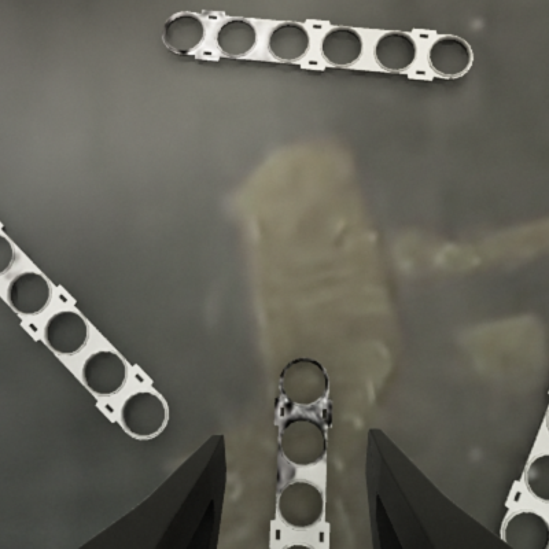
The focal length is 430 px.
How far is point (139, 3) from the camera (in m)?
0.167
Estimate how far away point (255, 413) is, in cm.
14.9
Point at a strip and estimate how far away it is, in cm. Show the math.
Location: (319, 479)
Opposite edges: (277, 452), (326, 453)
Span in the image = √((326 - 277)² + (453 - 452)²) = 49 px
True span ≈ 1.6 cm
Depth = focal length · true span / span in the image = 430 · 1.6 / 49 = 14.0 cm
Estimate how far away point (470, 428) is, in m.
0.147
